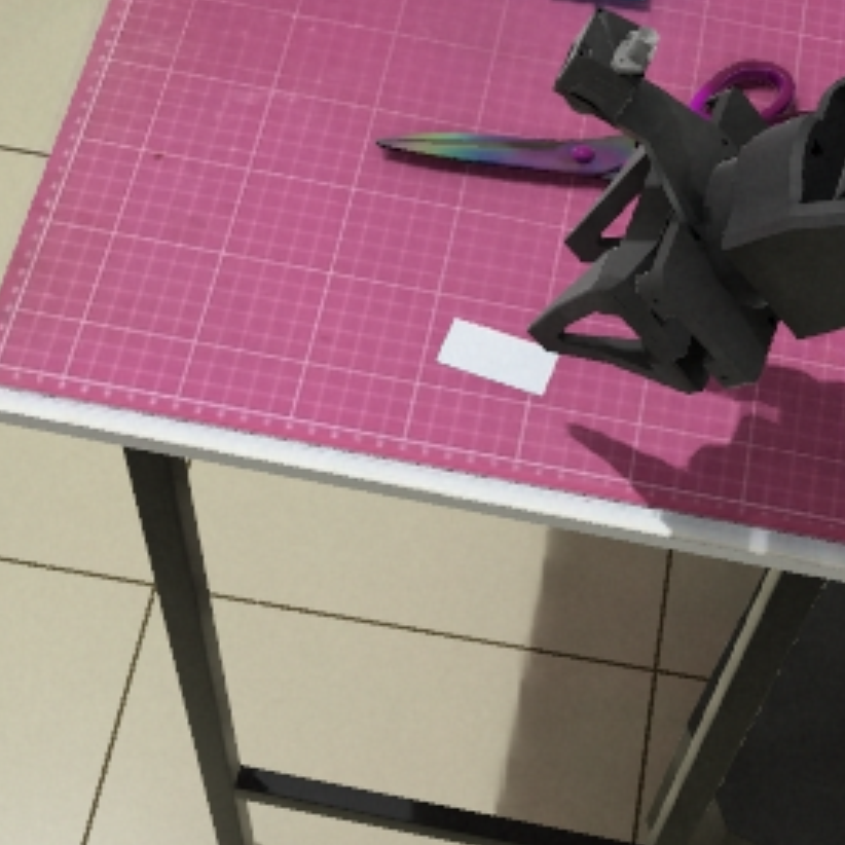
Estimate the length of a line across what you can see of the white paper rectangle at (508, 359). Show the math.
True span ~ 5.0 cm
Opposite edges: (444, 339), (551, 373)
Apparent span = sqrt((551 - 444)**2 + (373 - 339)**2) = 112 px
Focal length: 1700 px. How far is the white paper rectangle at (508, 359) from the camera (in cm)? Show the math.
Depth = focal length * true span / apparent span = 1700 * 5.0 / 112 = 75.9 cm
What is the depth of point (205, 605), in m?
1.03
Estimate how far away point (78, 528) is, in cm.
157.3
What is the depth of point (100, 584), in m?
1.55
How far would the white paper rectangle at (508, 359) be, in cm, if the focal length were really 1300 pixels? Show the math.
Depth = focal length * true span / apparent span = 1300 * 5.0 / 112 = 58.0 cm
